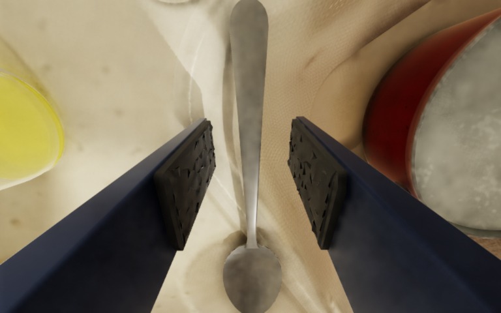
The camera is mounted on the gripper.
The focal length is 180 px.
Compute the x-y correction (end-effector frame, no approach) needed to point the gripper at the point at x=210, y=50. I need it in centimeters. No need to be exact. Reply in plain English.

2 centimeters left and 4 centimeters up should do it.

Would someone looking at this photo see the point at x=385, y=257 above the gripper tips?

No.

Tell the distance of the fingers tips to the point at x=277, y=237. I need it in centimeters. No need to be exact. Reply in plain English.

7 centimeters from the fingertips.

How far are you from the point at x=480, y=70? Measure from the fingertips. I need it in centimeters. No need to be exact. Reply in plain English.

20 centimeters in a straight line.

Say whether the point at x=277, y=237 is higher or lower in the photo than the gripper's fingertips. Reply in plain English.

The point at x=277, y=237 is lower in the photo.

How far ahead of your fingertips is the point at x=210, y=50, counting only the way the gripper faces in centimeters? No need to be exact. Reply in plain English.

2 centimeters in the pointing direction.

